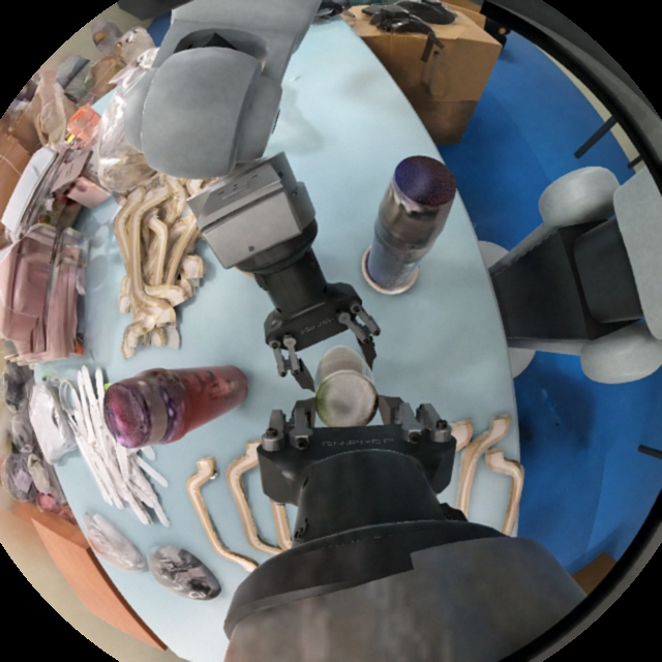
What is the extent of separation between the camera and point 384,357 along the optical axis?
1.307 ft

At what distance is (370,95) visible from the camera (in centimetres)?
43.3

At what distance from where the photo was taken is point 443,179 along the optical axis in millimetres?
170

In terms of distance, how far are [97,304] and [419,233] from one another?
65.9 centimetres

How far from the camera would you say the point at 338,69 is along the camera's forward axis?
0.447 m

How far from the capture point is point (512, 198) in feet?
3.652

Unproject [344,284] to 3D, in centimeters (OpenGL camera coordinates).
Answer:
(1.3, 4.2, -24.4)

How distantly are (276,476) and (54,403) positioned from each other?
30.47 inches

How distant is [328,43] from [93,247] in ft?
2.790

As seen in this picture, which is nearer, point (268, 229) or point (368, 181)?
point (268, 229)

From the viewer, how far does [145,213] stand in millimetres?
396

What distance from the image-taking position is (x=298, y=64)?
1.506 ft

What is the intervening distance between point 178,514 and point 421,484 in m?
0.592

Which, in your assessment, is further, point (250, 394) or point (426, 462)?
point (250, 394)

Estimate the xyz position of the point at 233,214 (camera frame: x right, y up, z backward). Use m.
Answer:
(-0.039, 0.047, -0.097)

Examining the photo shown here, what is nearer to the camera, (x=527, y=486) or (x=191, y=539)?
(x=191, y=539)

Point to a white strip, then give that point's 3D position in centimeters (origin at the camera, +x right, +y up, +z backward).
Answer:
(112, 449), at (-46.8, -25.4, -40.6)

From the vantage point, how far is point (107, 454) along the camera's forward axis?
39.2 centimetres

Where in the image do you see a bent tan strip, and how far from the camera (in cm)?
[139,215], 38.8 cm
